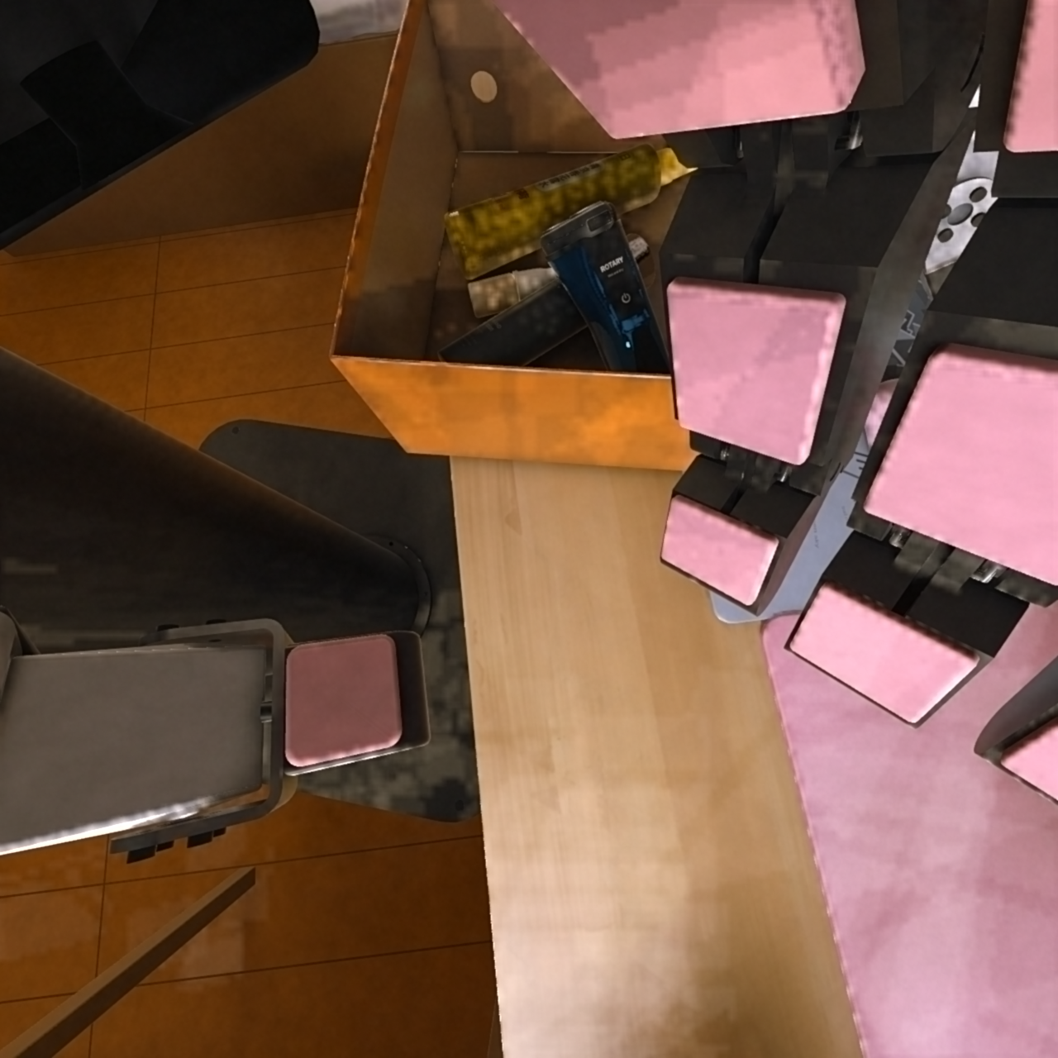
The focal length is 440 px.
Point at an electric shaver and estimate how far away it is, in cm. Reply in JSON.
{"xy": [622, 297], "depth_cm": 27.7}
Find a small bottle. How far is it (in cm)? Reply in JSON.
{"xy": [483, 291], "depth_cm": 33.4}
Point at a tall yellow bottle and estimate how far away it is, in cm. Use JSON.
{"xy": [485, 245], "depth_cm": 33.1}
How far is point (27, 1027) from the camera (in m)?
0.893
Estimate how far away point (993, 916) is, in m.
0.249
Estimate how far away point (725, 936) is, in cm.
25.6
